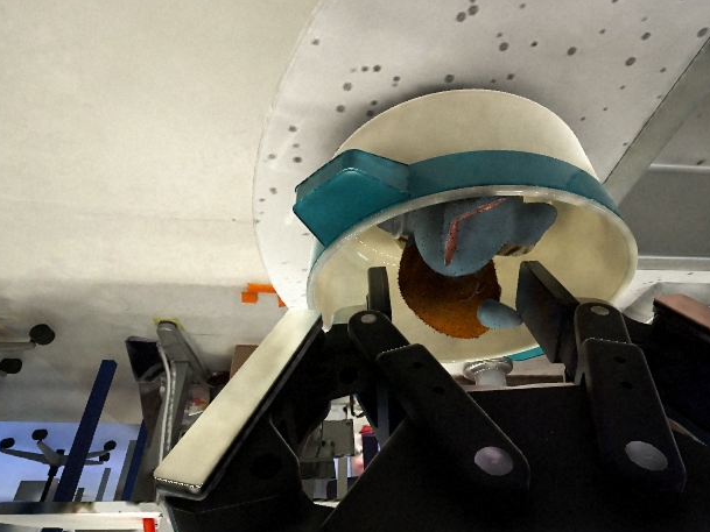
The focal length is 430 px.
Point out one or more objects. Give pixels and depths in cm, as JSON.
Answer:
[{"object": "chair", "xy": [40, 338], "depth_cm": 146.3}, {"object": "orange bracket", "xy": [251, 297], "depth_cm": 130.6}, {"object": "plush toy", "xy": [463, 271], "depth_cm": 13.6}]

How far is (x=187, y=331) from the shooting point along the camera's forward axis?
155.1 centimetres

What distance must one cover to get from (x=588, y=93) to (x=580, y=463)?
141 millimetres

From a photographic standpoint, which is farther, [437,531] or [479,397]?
[479,397]

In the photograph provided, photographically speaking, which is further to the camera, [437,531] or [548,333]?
[548,333]

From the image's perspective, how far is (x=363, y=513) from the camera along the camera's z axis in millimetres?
70

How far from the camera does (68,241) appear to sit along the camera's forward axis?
44.41 inches

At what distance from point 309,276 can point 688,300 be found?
114 mm

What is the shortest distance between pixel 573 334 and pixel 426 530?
81 millimetres

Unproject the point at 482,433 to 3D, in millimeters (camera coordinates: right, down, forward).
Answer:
(23, 30, 75)

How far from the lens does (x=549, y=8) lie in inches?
5.36

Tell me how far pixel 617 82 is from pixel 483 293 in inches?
3.71

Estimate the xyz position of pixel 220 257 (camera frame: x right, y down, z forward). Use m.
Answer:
(-0.372, -0.022, 1.191)

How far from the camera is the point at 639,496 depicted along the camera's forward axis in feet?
0.217

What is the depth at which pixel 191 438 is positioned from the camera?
0.078 metres

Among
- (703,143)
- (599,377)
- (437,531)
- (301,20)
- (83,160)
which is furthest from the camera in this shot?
(83,160)

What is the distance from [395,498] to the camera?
72mm

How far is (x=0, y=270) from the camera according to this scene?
123.3cm
